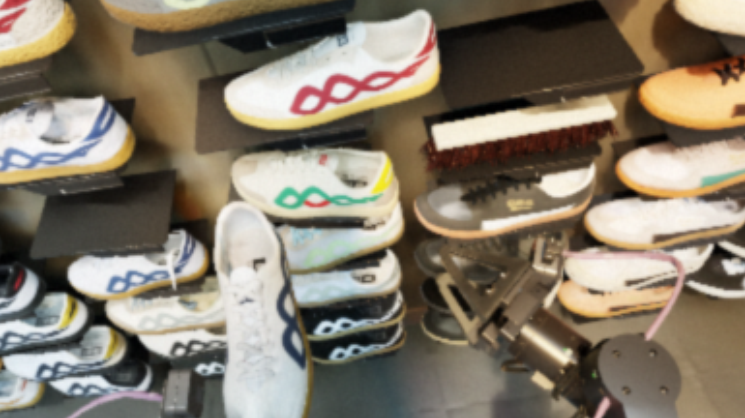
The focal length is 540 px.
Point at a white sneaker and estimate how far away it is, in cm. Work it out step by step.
Location: (345, 82)
Edge pixels: (226, 104), (437, 45)
Apparent size = sqrt((437 - 226)**2 + (104 - 45)**2) = 219 px
True size ~ 24.5 cm
Distance from the camera = focal length * true size / apparent size = 540 * 24.5 / 219 = 60.4 cm
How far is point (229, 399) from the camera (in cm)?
52.3
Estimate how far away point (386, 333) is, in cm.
127.2
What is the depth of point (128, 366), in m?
1.339
